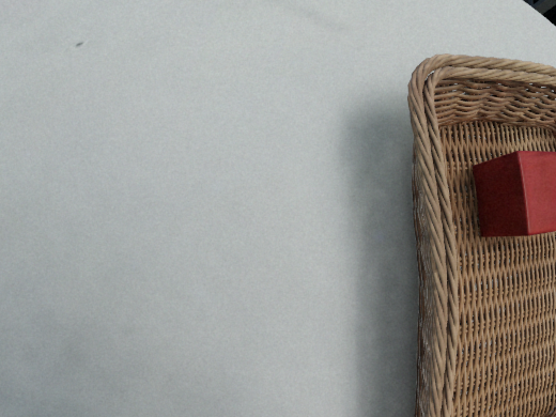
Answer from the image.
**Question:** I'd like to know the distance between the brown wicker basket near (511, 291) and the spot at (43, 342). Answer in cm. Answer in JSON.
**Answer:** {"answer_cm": 33.4}

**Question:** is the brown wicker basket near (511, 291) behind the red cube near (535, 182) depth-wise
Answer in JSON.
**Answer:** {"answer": true}

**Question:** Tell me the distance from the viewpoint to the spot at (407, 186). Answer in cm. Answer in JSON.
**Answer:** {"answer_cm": 23.1}

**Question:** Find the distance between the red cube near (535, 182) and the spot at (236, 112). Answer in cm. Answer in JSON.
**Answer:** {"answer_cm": 19.0}

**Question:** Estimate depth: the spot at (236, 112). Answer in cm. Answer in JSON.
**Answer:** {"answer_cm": 22.3}

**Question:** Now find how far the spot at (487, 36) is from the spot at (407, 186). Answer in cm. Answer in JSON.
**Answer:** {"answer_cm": 16.6}

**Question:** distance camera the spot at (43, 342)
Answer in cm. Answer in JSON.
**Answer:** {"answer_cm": 19.4}

